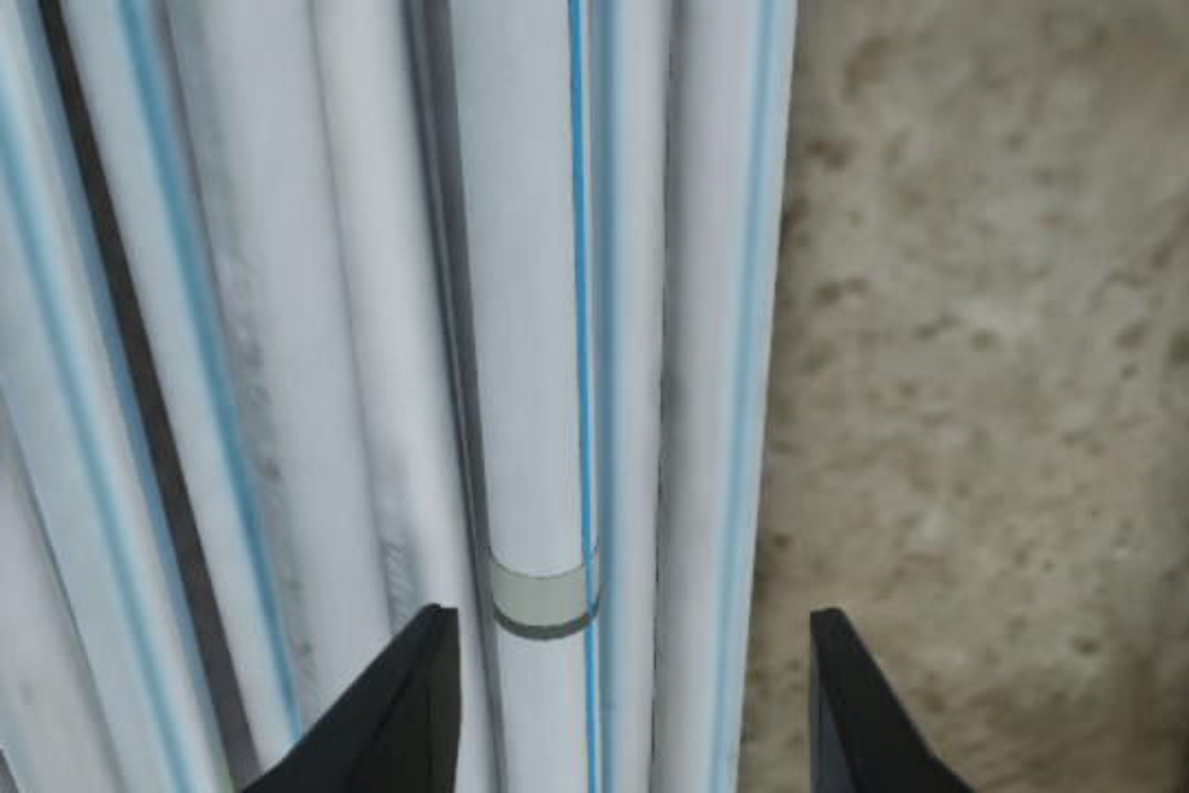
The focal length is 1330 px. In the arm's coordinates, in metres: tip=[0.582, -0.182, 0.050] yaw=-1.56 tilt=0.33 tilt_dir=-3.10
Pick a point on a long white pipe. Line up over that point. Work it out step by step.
Long white pipe: at (538, 551)
Spot straight below the gripper: (658, 279)
Offset right in the picture: about -0.018 m
Offset up in the picture: about -0.036 m
Picture right, in the arm's axes = (cos(yaw), sin(yaw)) = (cos(-1.56), sin(-1.56)) = (0.011, -1.000)
Picture up, in the arm's axes = (-sin(yaw), cos(yaw)) = (1.000, 0.011)
Move = offset right * picture right + offset up * picture up = -0.018 * (0.011, -1.000) + (-0.036) * (1.000, 0.011) = (-0.036, 0.018) m
Target = tip + move = (0.582, -0.182) + (-0.036, 0.018) = (0.546, -0.164) m
Length of the move = sqrt((-0.036)^2 + 0.018^2) = 0.040 m
Lined up before the move (within 0.02 m)? 0.040 >= 0.02, so no
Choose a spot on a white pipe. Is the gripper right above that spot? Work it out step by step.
White pipe: at (287, 205)
Spot straight below the gripper: (658, 279)
Offset right in the picture: about -0.046 m
Offset up in the picture: about 0.022 m
Picture right, in the arm's axes = (cos(yaw), sin(yaw)) = (cos(-1.56), sin(-1.56)) = (0.011, -1.000)
Picture up, in the arm's axes = (-sin(yaw), cos(yaw)) = (1.000, 0.011)
Move = offset right * picture right + offset up * picture up = -0.046 * (0.011, -1.000) + 0.022 * (1.000, 0.011) = (0.021, 0.046) m
Target = tip + move = (0.582, -0.182) + (0.021, 0.046) = (0.603, -0.136) m
Length of the move = sqrt(0.021^2 + 0.046^2) = 0.051 m
Lined up (within 0.02 m)? 0.051 >= 0.02, so no
